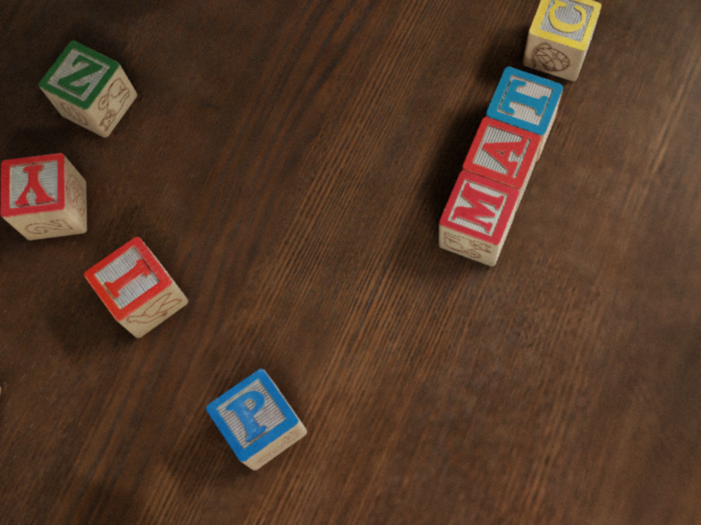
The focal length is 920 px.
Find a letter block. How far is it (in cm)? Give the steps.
Position in the image: (561, 36)
Edge pixels: (531, 24), (589, 43)
Apparent span = sqrt((589 - 531)^2 + (43 - 24)^2) = 61 px
Physical span: about 3.0 cm
Depth = focal length * physical span / apparent span = 920 * 3.0 / 61 = 45.2 cm
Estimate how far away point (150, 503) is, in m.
0.413
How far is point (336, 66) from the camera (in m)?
0.485
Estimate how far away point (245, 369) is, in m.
0.432
